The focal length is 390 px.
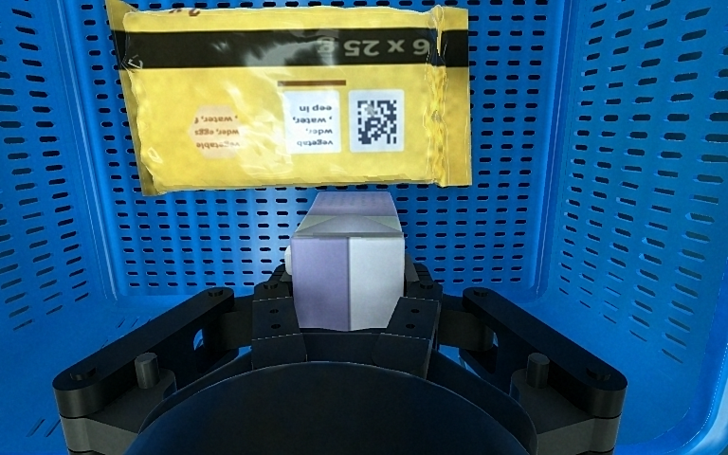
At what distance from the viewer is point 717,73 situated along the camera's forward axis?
14.5cm

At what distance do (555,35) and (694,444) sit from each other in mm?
200

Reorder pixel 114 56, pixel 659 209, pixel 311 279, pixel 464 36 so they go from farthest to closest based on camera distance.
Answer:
1. pixel 659 209
2. pixel 114 56
3. pixel 464 36
4. pixel 311 279

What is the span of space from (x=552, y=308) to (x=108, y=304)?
0.900ft

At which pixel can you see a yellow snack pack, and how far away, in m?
[253, 111], 0.161 m

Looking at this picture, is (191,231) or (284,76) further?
(191,231)

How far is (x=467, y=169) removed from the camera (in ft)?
0.65

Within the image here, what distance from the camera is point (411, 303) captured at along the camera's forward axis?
0.387 feet

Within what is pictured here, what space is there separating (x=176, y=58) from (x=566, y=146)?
20.1 cm

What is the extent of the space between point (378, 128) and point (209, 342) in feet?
0.34

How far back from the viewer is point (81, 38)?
21.1cm

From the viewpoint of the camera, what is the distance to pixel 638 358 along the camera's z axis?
0.18 metres

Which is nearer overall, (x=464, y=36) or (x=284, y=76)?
(x=284, y=76)

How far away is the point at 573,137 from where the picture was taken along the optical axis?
216mm

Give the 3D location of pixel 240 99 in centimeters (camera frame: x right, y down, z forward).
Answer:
(-5.0, -5.2, 16.0)

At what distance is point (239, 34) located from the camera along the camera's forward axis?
15.5 centimetres

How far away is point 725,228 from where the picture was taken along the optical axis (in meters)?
0.14

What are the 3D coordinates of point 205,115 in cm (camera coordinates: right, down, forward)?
(-6.5, -4.6, 16.2)
